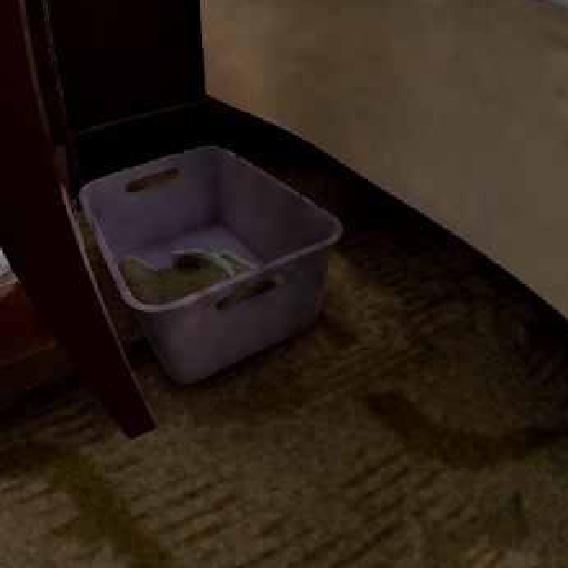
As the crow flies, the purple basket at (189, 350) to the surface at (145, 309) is 5.4 centimetres.
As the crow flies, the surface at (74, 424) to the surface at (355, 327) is 24.4 centimetres.
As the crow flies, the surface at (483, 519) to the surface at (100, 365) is 25.5 centimetres.
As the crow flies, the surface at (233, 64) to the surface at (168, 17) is 20.0 centimetres.
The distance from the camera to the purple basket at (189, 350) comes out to 26.3 centimetres.
